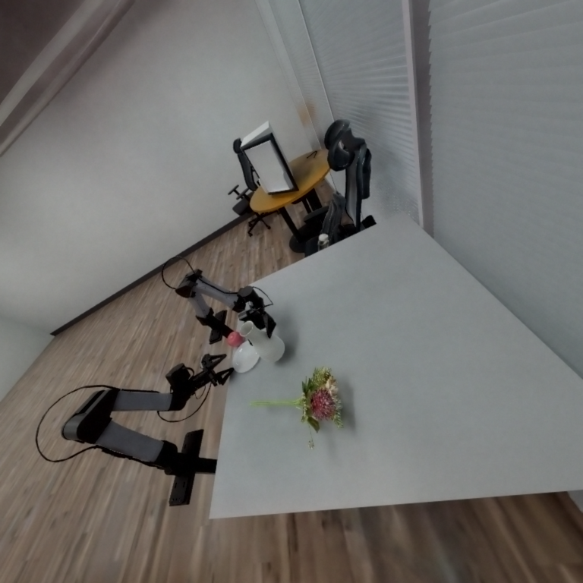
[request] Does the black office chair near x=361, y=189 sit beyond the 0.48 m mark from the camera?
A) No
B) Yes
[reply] B) Yes
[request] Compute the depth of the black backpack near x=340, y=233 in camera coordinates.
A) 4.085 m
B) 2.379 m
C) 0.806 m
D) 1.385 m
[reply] D) 1.385 m
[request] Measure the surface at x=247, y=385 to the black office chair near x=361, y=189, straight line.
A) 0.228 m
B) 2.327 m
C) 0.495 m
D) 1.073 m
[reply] D) 1.073 m
